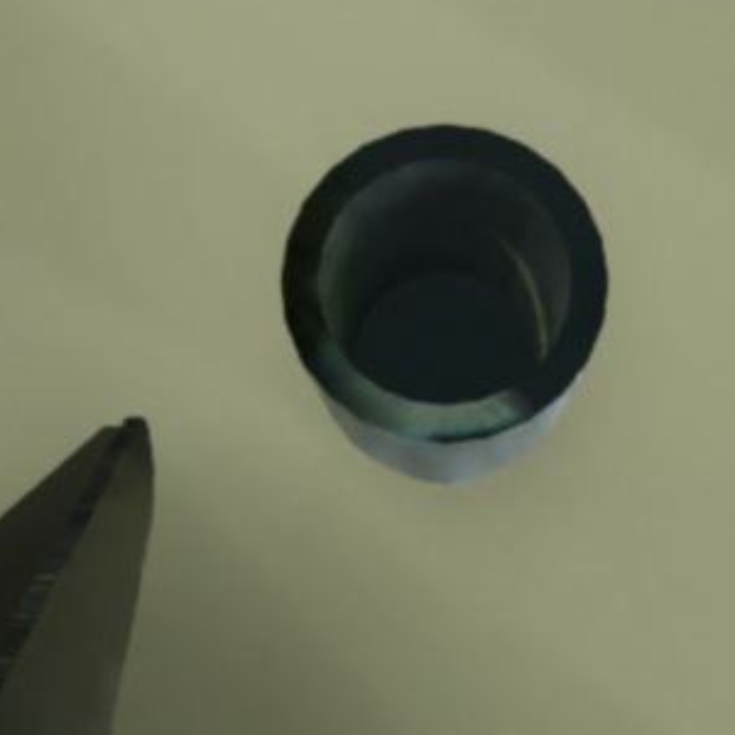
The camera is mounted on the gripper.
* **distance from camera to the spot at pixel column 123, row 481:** 3.6 in.
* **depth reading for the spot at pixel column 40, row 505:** 3.4 in.
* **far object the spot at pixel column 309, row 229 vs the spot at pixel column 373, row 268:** The spot at pixel column 373, row 268.
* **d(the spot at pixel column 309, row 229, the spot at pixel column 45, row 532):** 1.5 in.
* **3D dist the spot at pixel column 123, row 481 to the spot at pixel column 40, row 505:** 0.3 in.
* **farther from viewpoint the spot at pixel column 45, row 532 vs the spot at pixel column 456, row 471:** The spot at pixel column 456, row 471.
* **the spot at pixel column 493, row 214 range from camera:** 4.8 in.
